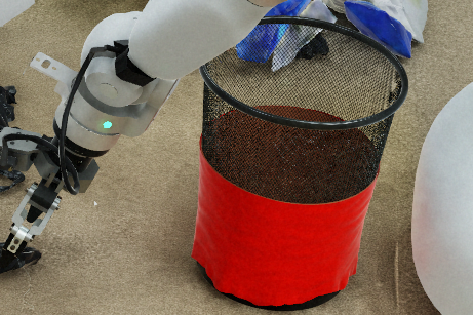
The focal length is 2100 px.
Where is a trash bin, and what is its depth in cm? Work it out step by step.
Pixel: (313, 213)
Edges: (200, 138), (374, 188)
Apparent size = √((374 - 200)² + (188 - 138)²) = 181 px
Physical size ≈ 20.4 cm
Depth = focal length × physical size / apparent size = 2100 × 20.4 / 181 = 236.7 cm
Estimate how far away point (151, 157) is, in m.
2.649
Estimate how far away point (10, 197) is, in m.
2.532
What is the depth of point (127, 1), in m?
2.980
